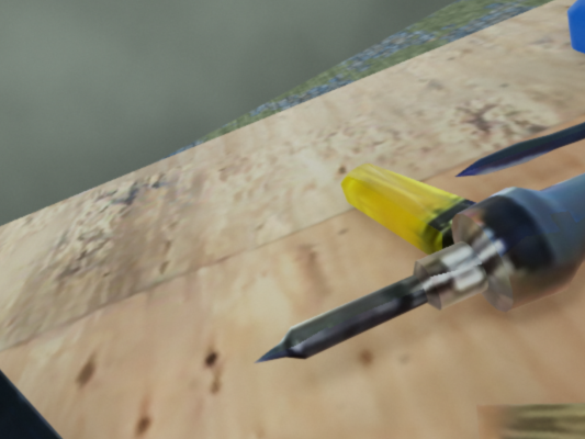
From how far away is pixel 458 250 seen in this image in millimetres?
138

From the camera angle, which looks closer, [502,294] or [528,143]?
[502,294]

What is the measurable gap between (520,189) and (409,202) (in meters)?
0.051

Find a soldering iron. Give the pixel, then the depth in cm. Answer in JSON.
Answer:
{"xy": [547, 248], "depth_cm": 12.9}

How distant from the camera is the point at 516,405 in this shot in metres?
0.113

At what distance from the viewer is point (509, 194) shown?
0.138 metres

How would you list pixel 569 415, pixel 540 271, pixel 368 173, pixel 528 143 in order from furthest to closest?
pixel 368 173
pixel 528 143
pixel 540 271
pixel 569 415

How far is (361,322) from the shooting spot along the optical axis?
0.446 ft

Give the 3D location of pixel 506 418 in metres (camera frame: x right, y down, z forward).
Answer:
(0.042, 0.039, 0.109)

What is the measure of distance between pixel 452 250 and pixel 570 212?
0.093ft

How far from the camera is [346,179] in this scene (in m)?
0.218

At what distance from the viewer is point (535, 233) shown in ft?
0.424

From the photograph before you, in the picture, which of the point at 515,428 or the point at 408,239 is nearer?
the point at 515,428

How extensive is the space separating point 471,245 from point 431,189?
5.3cm

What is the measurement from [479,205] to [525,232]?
0.046 feet

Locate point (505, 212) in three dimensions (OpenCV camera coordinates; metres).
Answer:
(0.051, -0.002, 0.133)

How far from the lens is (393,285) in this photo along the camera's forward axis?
0.140m

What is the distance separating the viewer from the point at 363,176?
0.212m
